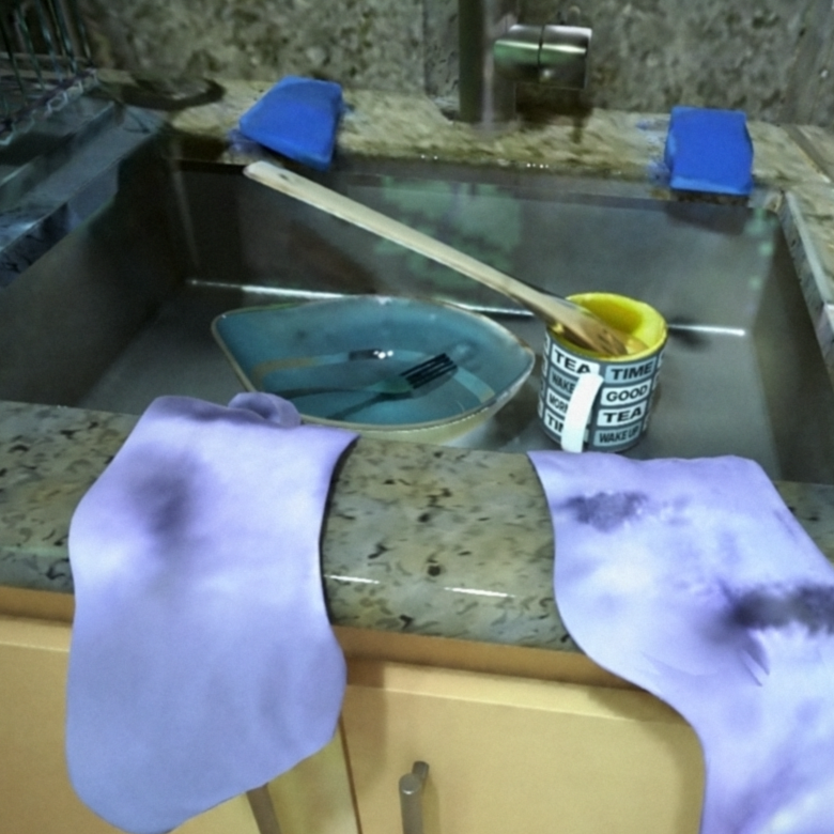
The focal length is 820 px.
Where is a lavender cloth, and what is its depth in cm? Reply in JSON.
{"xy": [164, 580], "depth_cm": 31.6}
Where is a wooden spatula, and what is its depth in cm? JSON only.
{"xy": [581, 330], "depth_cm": 56.2}
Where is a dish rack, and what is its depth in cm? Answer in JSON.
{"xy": [16, 161], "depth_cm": 59.9}
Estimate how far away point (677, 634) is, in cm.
30.6
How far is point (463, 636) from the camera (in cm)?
33.0
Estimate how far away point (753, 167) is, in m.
0.661
